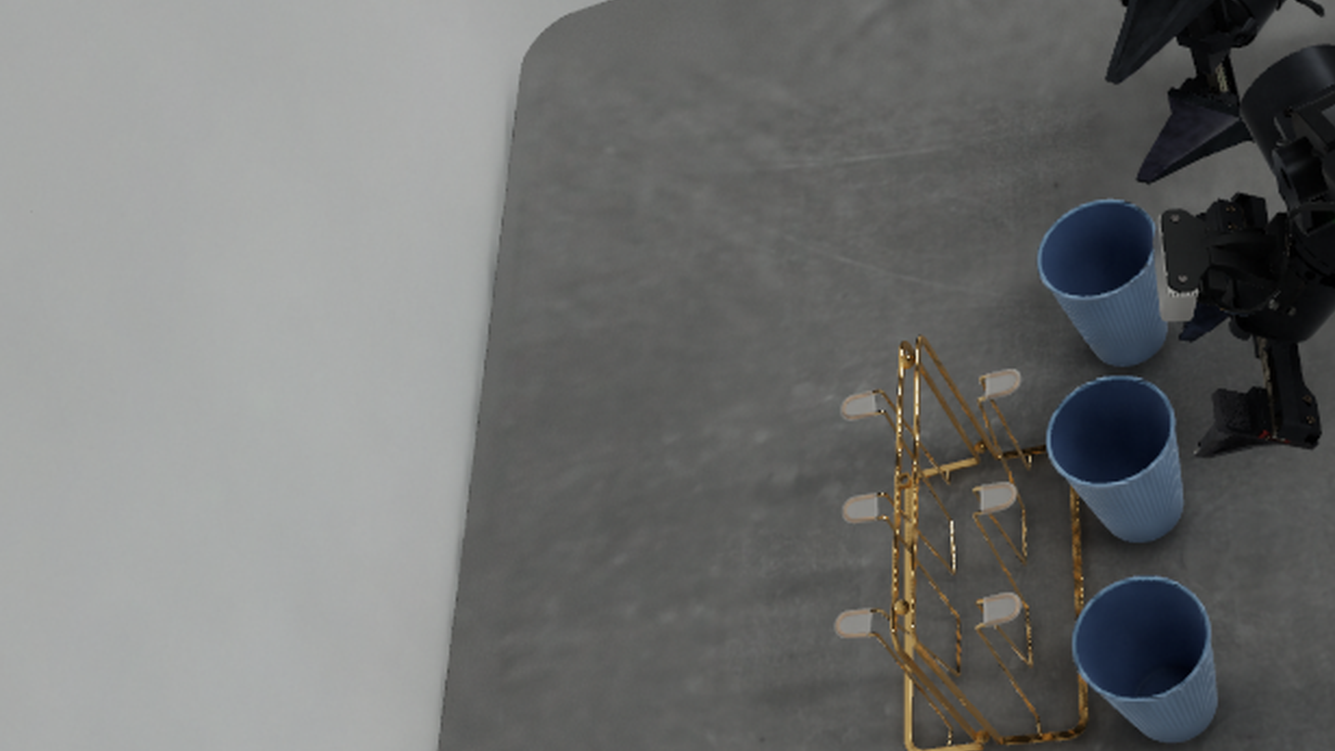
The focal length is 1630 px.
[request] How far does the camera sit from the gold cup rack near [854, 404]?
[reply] 110.5 cm
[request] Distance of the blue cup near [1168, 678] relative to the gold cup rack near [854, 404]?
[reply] 27.9 cm
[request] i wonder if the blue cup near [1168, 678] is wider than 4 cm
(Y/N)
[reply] Y
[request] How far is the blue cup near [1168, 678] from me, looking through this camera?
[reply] 108.1 cm
